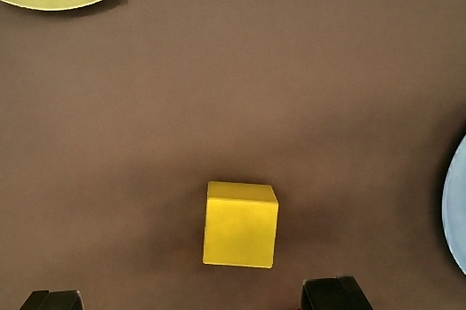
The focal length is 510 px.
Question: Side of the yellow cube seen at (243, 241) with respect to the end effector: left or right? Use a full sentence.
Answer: In this image, the yellow cube seen at (243, 241) sits on the gripper's right.

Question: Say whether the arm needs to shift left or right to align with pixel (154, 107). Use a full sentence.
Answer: Relative to the gripper, pixel (154, 107) is on the left.

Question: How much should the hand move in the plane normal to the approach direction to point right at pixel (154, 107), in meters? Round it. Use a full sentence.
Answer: To center pixel (154, 107) on the tool axis, the gripper moves 0.04m left and 0.05m up.

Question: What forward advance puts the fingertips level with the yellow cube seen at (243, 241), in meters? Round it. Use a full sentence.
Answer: Along the tool axis, the yellow cube seen at (243, 241) sits beyond the tool tip by 0.18m.

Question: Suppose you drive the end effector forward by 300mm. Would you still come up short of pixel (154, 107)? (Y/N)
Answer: N

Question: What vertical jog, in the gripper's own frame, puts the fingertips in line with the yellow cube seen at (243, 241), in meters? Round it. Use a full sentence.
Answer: The up/down move of the end effector in its own frame that lines it up with the yellow cube seen at (243, 241) is 0.04m down.

